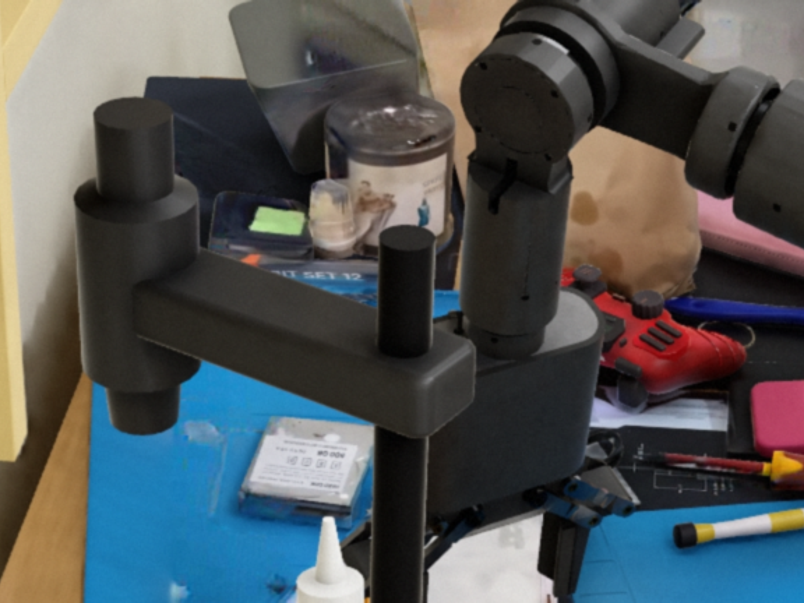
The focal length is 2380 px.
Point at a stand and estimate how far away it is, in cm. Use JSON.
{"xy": [144, 244], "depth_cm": 90.3}
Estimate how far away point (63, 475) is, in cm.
150.5
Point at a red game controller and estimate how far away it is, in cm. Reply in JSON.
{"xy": [645, 323], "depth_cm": 159.3}
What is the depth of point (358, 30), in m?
1.816
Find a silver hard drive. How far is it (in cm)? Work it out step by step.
Pixel: (304, 462)
Endpoints: (251, 462), (365, 477)
Size in the image = √((365 - 251)² + (477 - 462)²) = 115 px
Actual size ≈ 7.3 cm
Distance from the camera = focal length · actual size / size in the image = 2380 · 7.3 / 115 = 151.1 cm
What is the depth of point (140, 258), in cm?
90.5
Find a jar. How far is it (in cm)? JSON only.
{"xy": [418, 147], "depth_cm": 172.3}
